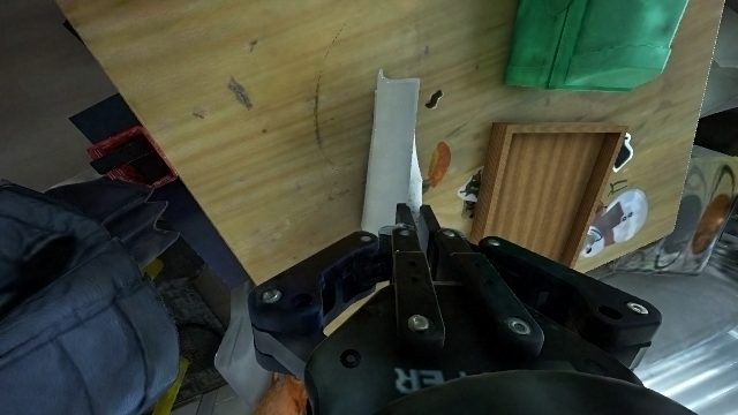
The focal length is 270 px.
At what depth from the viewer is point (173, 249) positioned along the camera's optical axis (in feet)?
3.850

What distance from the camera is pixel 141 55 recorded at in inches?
8.39

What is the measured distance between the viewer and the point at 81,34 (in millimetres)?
201

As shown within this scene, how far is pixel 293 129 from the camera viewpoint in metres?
0.259

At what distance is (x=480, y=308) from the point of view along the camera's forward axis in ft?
0.262

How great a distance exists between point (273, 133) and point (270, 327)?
21.3 centimetres

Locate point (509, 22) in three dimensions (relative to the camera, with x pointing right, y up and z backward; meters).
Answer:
(0.135, 0.178, -0.263)

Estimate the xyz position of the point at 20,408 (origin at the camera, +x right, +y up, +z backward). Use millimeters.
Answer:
(-329, -190, -259)

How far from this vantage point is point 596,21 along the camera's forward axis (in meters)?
0.196

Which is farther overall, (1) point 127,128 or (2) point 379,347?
(1) point 127,128

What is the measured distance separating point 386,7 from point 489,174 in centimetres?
19.7

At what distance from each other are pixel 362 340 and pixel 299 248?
9.84 inches

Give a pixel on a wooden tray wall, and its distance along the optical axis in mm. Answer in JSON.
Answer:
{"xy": [488, 186], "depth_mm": 315}

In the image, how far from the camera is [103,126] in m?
0.663

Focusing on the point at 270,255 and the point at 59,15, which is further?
the point at 59,15

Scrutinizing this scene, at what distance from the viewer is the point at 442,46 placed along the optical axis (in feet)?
0.849

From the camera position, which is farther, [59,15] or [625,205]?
[59,15]

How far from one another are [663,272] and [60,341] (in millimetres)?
1748
